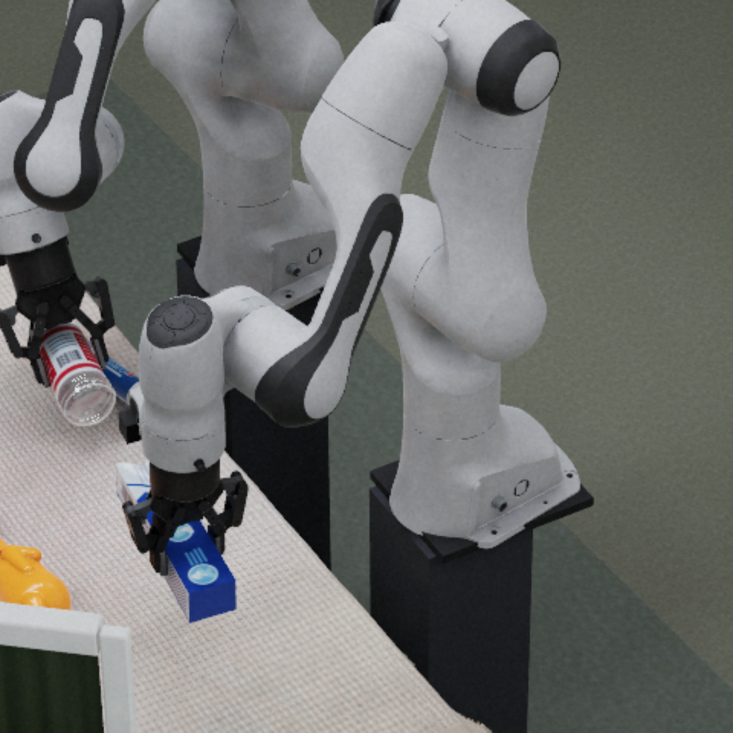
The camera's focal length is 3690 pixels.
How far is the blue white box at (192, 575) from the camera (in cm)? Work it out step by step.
Physical span ≈ 6.8 cm
Edges: (171, 588), (223, 558)
Span in the image = sqrt((223 - 171)^2 + (588 - 558)^2) = 60 px
Depth = focal length * physical span / span in the image = 3690 * 6.8 / 60 = 418.2 cm
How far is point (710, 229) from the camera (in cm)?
586.6
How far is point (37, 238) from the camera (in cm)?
428.4
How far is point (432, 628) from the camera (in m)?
4.32
